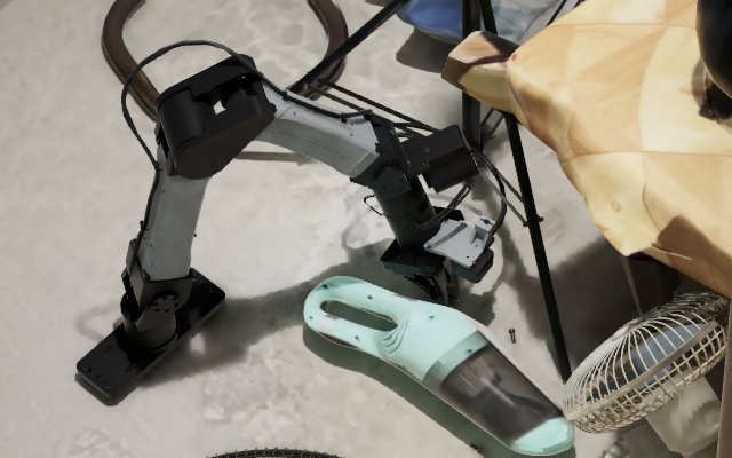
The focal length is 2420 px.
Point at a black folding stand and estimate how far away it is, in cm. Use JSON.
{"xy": [476, 131], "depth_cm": 302.1}
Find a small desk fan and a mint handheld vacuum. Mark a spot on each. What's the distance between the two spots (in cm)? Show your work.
Small desk fan: at (683, 416), depth ≈ 264.3 cm
Mint handheld vacuum: at (463, 362), depth ≈ 284.4 cm
Gap across the image ≈ 23.6 cm
Depth gap = 284.4 - 264.3 = 20.1 cm
Total distance = sqrt(gap across the image^2 + depth gap^2) = sqrt(23.6^2 + 20.1^2) = 31.0 cm
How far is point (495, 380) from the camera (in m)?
2.829
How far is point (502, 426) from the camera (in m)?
2.815
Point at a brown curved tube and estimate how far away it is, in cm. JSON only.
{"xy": [120, 50], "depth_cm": 323.5}
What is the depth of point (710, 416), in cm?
264.8
